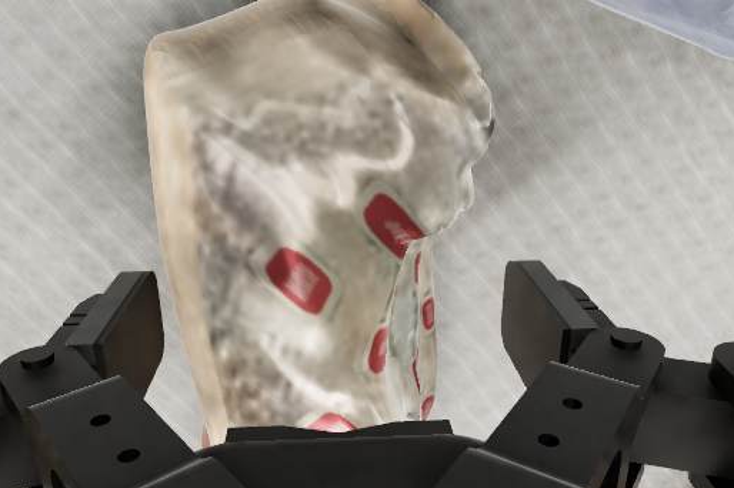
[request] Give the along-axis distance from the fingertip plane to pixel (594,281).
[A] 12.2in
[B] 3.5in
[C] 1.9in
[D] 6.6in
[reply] [C]
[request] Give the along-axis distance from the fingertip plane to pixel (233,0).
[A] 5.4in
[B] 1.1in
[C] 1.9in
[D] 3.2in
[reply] [C]
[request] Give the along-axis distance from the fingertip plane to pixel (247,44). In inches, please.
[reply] 0.4in
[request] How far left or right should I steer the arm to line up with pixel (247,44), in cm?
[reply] Left by 1.8cm
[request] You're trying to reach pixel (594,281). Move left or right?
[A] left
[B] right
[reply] [B]
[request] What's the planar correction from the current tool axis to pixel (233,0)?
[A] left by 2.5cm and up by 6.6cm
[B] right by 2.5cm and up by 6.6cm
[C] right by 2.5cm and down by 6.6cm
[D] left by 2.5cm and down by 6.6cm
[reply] [A]
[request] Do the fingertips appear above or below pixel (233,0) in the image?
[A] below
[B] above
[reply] [A]
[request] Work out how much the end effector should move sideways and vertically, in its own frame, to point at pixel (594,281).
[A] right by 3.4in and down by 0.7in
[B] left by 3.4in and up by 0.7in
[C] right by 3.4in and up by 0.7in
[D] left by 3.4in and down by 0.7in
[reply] [A]
